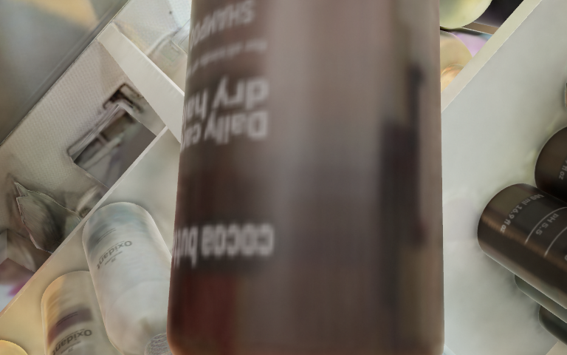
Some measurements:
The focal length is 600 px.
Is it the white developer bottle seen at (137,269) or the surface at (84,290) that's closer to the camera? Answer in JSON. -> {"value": "white developer bottle seen at (137,269)"}
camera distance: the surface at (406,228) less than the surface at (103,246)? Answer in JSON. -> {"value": true}
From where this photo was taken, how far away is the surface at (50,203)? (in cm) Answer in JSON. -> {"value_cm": 98.9}
